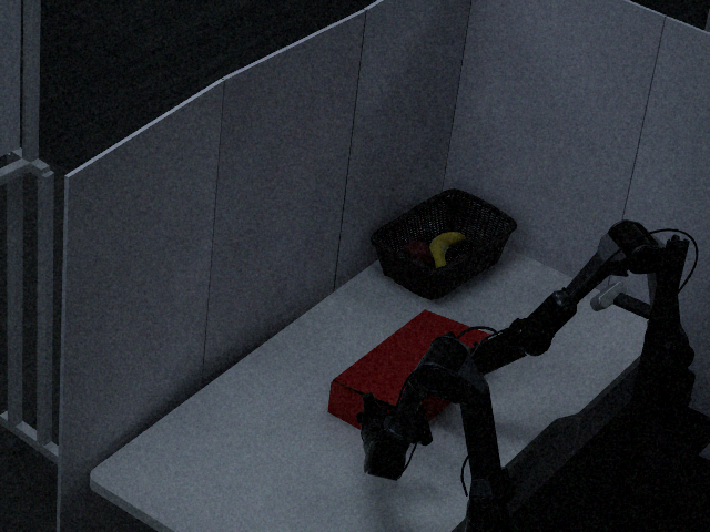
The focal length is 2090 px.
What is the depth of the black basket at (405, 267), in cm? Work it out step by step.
Real size ≈ 19.8 cm
Edge pixels: (422, 203), (468, 279)
Size in the image = √((468 − 422)² + (279 − 203)²) = 89 px
Depth = focal length × real size ÷ size in the image = 2090 × 19.8 ÷ 89 = 465.0 cm
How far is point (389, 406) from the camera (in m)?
4.01
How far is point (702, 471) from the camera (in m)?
3.97
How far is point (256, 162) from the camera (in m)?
3.90
